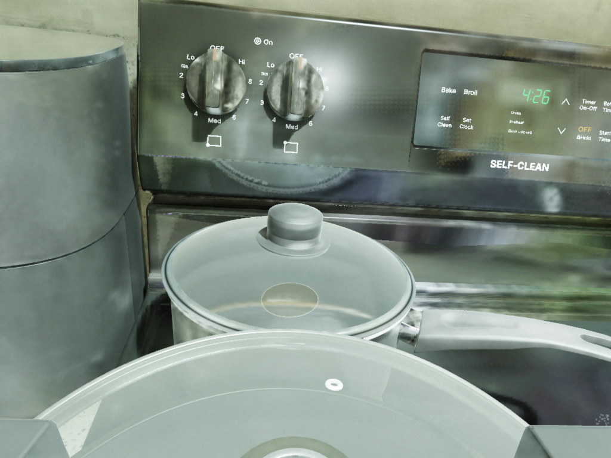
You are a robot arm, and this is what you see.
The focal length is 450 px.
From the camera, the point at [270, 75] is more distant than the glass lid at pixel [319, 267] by 9.1 centimetres.
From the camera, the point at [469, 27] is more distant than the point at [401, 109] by 9.9 centimetres.
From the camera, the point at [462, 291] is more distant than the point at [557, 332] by 21.8 centimetres.
